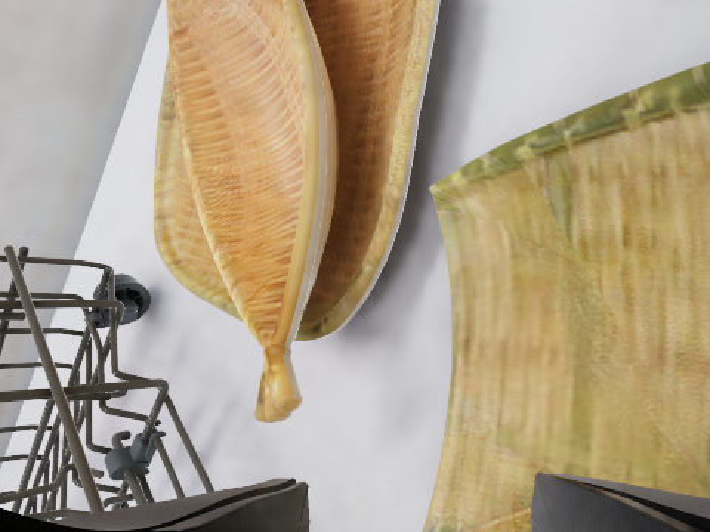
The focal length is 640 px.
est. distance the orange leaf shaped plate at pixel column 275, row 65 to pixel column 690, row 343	226 millimetres
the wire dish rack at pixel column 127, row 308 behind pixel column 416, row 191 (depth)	153 millimetres
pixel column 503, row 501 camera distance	196 millimetres
